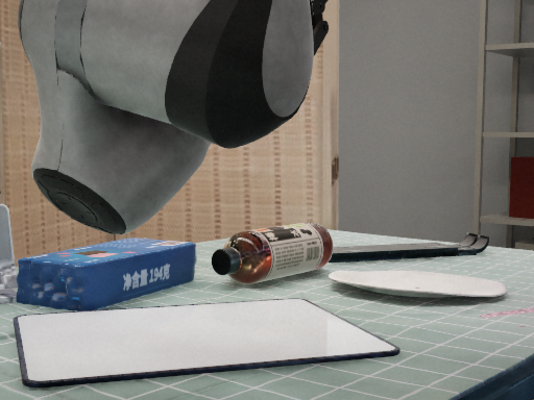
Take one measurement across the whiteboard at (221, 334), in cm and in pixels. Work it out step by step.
True size ≈ 29.6 cm
Edge pixels: (17, 352), (354, 324)
Size in the image = √((354 − 17)² + (352 − 324)²) = 338 px
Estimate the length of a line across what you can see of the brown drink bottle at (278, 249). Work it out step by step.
True size ≈ 6.2 cm
Edge pixels: (274, 227), (284, 277)
Size in the image = √((284 − 274)² + (277 − 227)²) = 51 px
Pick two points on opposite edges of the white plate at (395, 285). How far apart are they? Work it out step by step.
True size ≈ 20.1 cm
Edge pixels: (330, 279), (506, 288)
Size in the image = √((506 − 330)² + (288 − 279)²) = 176 px
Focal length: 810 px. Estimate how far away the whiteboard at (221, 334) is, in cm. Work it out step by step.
Depth = focal length × true size / size in the image = 810 × 29.6 / 338 = 70.9 cm
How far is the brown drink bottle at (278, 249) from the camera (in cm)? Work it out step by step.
Depth = focal length × true size / size in the image = 810 × 6.2 / 51 = 98.5 cm
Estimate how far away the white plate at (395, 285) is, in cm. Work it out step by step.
Depth = focal length × true size / size in the image = 810 × 20.1 / 176 = 92.5 cm
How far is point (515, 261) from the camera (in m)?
1.160
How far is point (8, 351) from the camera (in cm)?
65.9
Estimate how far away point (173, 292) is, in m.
0.913
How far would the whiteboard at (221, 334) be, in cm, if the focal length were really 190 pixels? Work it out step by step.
Depth = focal length × true size / size in the image = 190 × 29.6 / 338 = 16.6 cm
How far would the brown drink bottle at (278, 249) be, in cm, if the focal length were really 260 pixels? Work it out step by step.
Depth = focal length × true size / size in the image = 260 × 6.2 / 51 = 31.6 cm
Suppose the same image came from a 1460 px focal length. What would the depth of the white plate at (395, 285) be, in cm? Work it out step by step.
Depth = focal length × true size / size in the image = 1460 × 20.1 / 176 = 166.7 cm
